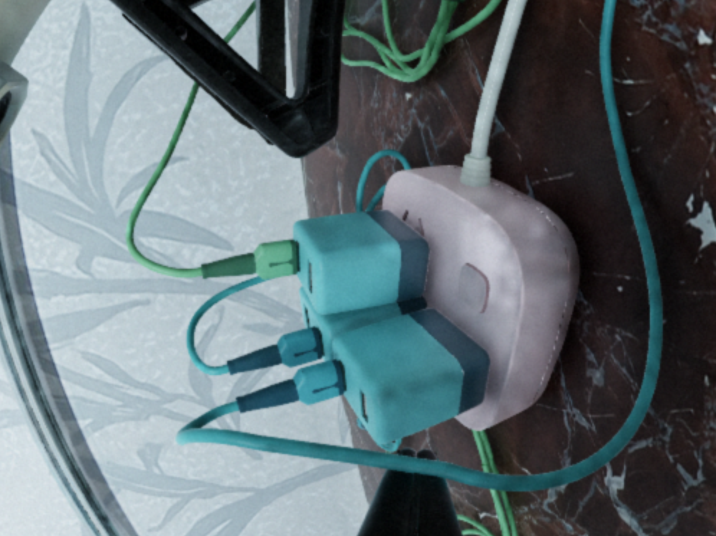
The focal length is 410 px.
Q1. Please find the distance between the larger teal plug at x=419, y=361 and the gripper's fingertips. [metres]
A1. approximately 0.046 m

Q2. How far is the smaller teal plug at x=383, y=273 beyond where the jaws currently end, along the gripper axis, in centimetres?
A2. approximately 7.4 cm

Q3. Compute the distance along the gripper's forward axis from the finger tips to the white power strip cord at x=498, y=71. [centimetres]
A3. approximately 8.6 cm

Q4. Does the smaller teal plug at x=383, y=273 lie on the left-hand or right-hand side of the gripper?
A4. left

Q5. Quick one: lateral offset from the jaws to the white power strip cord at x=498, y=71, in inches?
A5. 1.0 in to the right

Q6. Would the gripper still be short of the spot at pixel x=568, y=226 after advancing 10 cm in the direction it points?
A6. no

